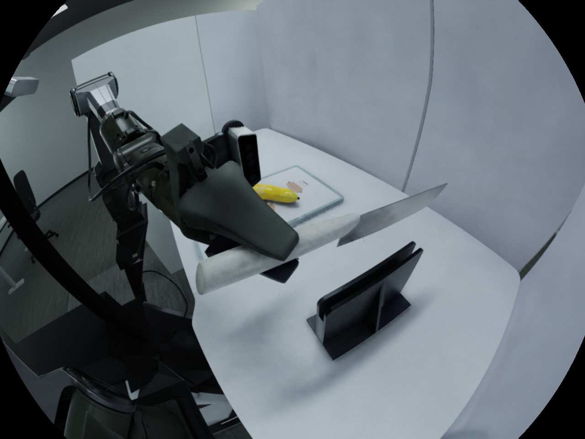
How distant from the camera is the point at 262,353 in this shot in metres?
0.277

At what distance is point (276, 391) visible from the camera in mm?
232

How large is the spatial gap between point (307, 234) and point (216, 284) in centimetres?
6.9

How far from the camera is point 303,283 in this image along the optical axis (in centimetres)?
36.8

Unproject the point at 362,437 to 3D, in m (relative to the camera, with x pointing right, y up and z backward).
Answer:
(0.091, -0.281, -0.168)

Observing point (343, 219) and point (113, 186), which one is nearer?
point (343, 219)

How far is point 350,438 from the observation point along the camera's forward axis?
0.170 meters

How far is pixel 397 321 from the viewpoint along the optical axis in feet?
0.959

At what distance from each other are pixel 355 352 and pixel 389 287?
11.1 centimetres

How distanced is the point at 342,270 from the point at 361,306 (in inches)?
5.41

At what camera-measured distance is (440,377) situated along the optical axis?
8.09 inches

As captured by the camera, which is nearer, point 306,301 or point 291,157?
point 306,301

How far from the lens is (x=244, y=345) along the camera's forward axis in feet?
0.945

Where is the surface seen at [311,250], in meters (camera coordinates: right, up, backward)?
(0.013, -0.022, -0.154)

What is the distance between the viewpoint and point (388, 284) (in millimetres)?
247

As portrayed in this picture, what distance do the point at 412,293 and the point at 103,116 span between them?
57.1 cm

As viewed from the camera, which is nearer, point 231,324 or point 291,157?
point 231,324
